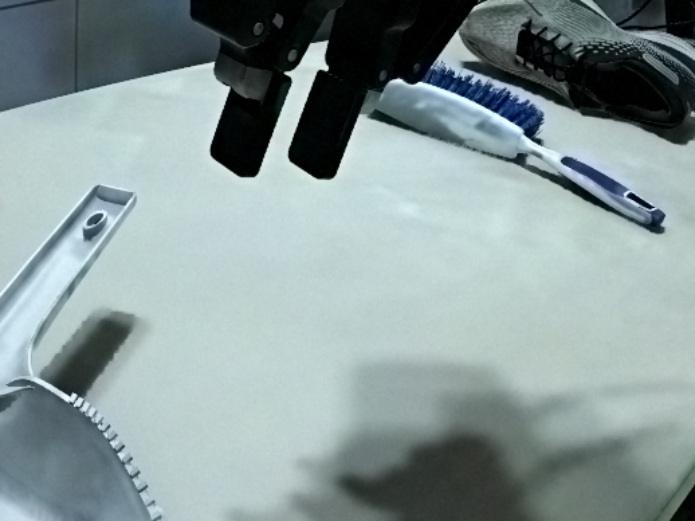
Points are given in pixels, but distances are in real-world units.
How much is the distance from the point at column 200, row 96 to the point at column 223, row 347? Around 0.367 m, point to point.
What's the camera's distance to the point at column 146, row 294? Roughly 0.460 m.
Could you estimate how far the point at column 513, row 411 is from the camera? I'd say 0.405 m.
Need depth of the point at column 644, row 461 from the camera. Depth: 0.378 m.
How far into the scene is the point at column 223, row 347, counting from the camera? Maybe 0.428 m.
